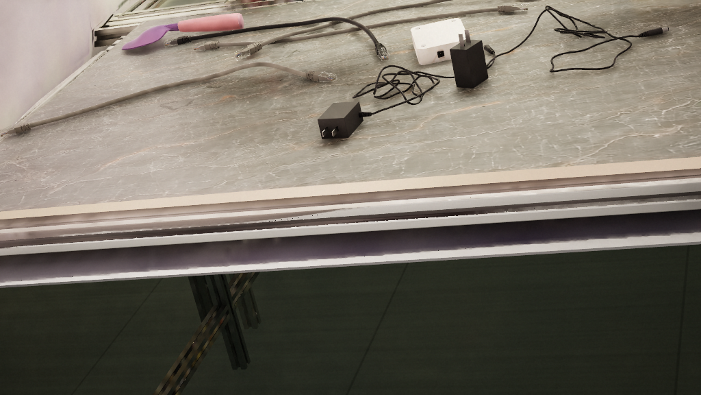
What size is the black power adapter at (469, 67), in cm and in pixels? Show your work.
Real size ≈ 6.0 cm
Edges: (464, 39), (473, 87)
Size in pixels = √((473 − 464)² + (87 − 39)²) = 49 px
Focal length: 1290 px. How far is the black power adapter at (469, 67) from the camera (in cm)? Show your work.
Distance from the camera = focal length × real size ÷ size in pixels = 1290 × 6.0 ÷ 49 = 158.0 cm
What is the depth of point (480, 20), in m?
1.791
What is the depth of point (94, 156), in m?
1.625
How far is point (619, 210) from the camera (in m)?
1.279
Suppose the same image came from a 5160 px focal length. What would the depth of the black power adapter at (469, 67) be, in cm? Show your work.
Distance from the camera = focal length × real size ÷ size in pixels = 5160 × 6.0 ÷ 49 = 631.8 cm
